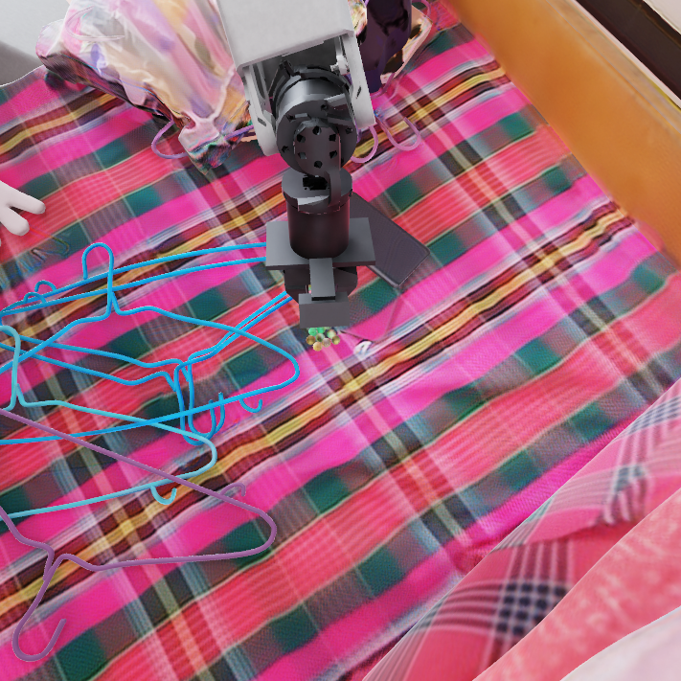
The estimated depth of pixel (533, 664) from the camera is 0.329 m.
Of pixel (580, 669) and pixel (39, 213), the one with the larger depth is pixel (39, 213).
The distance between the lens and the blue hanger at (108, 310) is 0.649 m.
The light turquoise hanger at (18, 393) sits 0.615 m from the camera.
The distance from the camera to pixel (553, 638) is 0.339 m.
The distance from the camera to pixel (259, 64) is 0.430 m.
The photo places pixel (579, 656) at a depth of 0.313 m.
